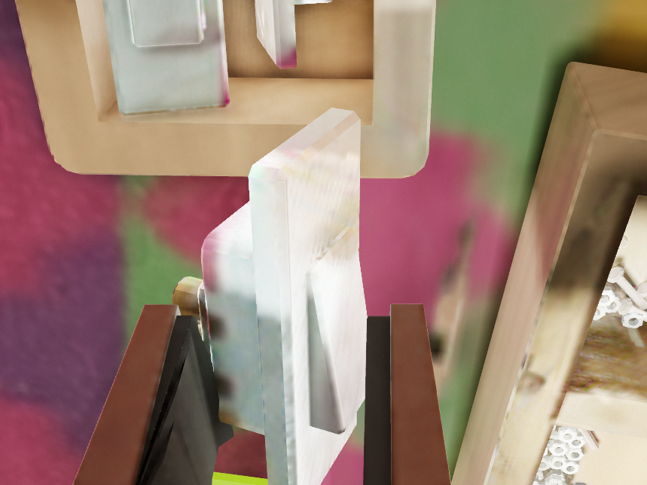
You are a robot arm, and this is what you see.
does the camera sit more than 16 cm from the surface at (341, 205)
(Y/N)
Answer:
N
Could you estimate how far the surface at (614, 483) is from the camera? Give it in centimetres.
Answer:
24.8
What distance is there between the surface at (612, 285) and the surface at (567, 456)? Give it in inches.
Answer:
2.6
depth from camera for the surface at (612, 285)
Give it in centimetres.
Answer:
20.7
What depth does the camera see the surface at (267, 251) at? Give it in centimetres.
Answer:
9.1
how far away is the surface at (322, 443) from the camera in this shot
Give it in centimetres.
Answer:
11.5
